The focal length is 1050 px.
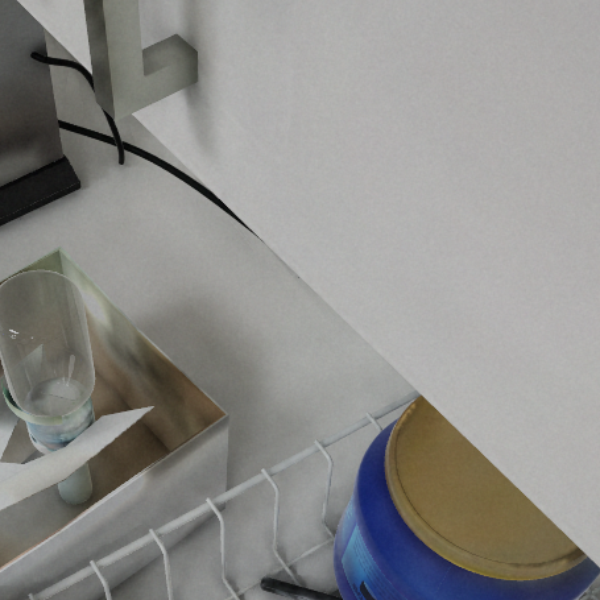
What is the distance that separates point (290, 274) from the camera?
980 millimetres

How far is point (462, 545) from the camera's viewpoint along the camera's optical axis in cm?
62.7

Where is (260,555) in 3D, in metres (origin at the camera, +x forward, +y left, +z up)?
(0.794, 0.030, -0.197)

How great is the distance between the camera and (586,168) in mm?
228

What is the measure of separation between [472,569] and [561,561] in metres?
0.052

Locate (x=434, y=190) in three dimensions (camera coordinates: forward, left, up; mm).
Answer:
(273, -34, 27)

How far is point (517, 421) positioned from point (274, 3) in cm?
13.1

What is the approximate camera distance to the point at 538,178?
0.241 meters

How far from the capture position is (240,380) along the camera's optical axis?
89.9cm

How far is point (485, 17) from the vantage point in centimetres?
23.2

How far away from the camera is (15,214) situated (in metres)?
0.996

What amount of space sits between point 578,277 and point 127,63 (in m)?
0.152

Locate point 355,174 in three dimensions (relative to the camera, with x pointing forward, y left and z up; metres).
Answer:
(0.298, -0.015, 0.034)

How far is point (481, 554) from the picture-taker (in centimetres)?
62.4

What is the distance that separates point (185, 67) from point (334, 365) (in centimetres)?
59.6

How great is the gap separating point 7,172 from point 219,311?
0.774 feet

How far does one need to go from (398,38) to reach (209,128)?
0.112 m

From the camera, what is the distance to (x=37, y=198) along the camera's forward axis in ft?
3.286

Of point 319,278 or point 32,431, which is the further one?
point 32,431
